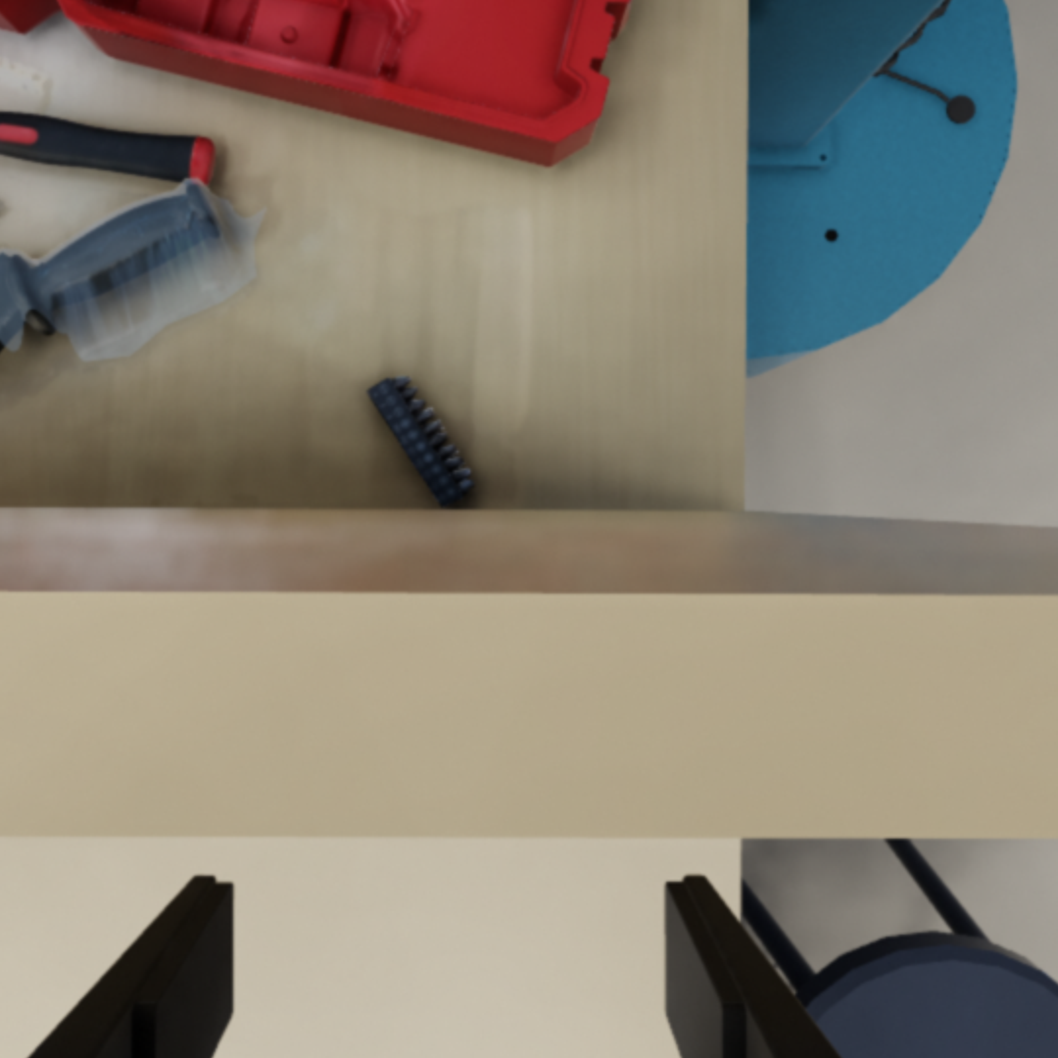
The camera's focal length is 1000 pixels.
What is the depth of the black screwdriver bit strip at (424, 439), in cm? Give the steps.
Real size: about 7.2 cm
Edges: (386, 380), (462, 496)
Size in pixels = sqrt((462 - 386)^2 + (496 - 380)^2) = 139 px
Depth = focal length * real size / size in pixels = 1000 * 7.2 / 139 = 51.8 cm
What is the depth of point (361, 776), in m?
0.07
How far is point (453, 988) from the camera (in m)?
0.52
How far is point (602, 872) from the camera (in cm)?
52.4
